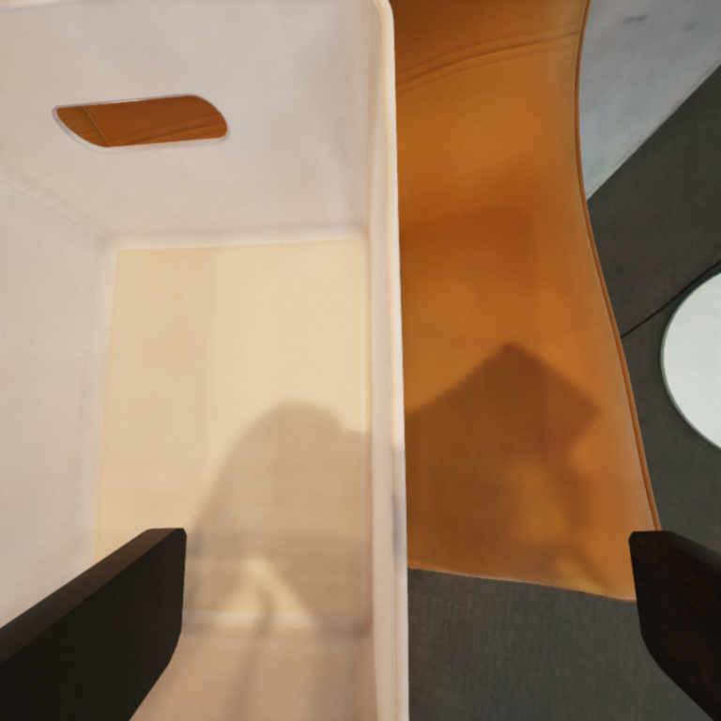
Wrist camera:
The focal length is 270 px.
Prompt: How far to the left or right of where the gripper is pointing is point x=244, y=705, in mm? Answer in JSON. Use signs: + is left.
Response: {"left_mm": 84}

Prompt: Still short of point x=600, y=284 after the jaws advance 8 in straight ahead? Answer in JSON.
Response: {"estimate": false}

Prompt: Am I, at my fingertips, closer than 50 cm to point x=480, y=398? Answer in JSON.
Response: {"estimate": true}

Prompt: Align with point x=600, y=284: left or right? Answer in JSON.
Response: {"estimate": "right"}

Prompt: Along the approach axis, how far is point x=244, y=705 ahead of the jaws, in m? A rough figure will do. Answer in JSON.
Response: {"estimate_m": 0.13}

